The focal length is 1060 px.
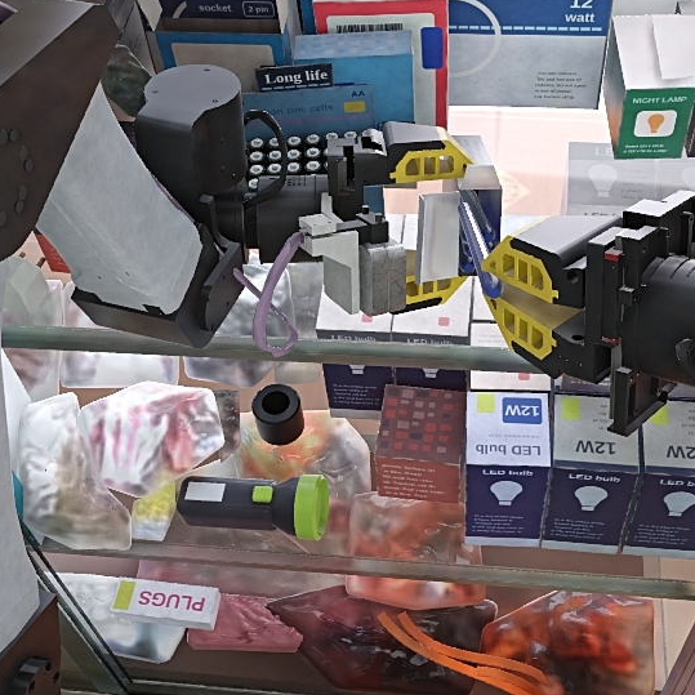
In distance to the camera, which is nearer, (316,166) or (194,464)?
(316,166)

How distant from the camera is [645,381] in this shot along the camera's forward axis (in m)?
0.500

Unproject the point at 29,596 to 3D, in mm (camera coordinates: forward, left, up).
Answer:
(503, 150, -118)

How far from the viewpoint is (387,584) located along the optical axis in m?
1.251

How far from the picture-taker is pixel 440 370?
105.7cm

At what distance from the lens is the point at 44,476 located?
103.6 cm

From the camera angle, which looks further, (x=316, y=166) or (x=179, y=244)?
(x=316, y=166)

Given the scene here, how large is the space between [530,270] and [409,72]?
0.313 m

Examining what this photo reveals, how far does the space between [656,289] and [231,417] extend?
0.722 meters

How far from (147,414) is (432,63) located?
464mm

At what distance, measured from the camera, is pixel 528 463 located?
0.919 m

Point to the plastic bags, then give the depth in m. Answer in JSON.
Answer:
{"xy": [59, 455], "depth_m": 1.055}

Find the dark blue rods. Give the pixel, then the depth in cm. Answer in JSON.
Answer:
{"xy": [475, 244], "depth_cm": 57.6}

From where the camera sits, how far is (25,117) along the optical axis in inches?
15.32

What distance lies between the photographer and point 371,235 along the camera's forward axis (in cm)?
60.4

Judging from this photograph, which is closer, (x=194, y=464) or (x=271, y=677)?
(x=194, y=464)

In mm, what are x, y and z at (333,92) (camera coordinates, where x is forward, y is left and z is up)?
(775, 10, 188)

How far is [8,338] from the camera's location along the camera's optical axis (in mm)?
782

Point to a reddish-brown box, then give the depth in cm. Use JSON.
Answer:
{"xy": [426, 455], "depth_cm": 102.4}

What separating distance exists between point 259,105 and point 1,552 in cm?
41.8
